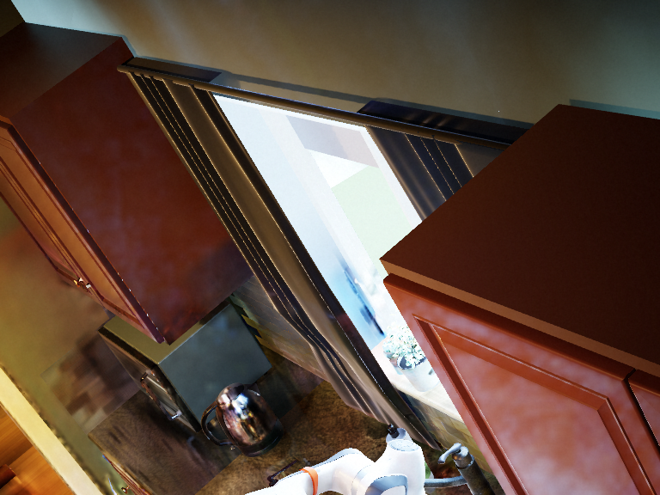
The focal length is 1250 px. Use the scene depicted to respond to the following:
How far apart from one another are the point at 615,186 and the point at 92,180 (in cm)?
201.2

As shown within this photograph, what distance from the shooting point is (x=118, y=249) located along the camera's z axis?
3412 mm

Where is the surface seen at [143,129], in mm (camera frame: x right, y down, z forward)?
(-504, -320, 3381)

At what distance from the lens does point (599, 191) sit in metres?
1.601

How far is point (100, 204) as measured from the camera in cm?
336.0

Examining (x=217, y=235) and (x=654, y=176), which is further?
(x=217, y=235)

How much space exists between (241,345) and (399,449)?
1.459m

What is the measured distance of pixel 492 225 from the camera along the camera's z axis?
165.8 centimetres

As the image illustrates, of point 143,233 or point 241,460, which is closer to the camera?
point 143,233

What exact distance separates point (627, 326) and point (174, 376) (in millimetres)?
2753

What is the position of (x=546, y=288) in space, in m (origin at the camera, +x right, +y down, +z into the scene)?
(0.259, 0.049, 1.486)

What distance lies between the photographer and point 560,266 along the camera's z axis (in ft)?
4.948

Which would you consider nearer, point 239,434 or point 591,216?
point 591,216

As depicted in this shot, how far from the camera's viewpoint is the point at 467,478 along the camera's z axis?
303.2 centimetres

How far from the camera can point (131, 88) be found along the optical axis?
3.340 metres

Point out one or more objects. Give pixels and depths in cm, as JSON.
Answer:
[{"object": "metal kettle", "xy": [251, 434], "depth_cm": 376.7}, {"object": "potted plant", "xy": [426, 381], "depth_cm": 317.7}, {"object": "faucet spout", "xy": [461, 479], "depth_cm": 304.1}]

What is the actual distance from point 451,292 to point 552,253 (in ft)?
0.469

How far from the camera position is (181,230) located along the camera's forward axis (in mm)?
3499
